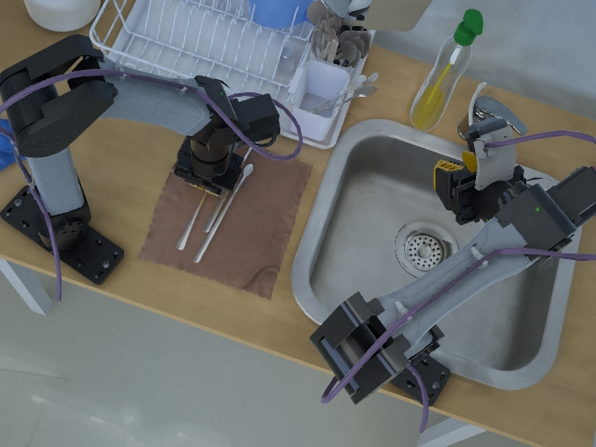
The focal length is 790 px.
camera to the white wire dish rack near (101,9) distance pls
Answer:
Approximately 4.2ft
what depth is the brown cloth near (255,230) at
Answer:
Approximately 4.3ft
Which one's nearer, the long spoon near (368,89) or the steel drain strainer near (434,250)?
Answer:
The long spoon
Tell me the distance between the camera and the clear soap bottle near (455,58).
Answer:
Approximately 4.0ft
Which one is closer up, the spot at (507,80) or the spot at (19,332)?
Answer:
The spot at (507,80)
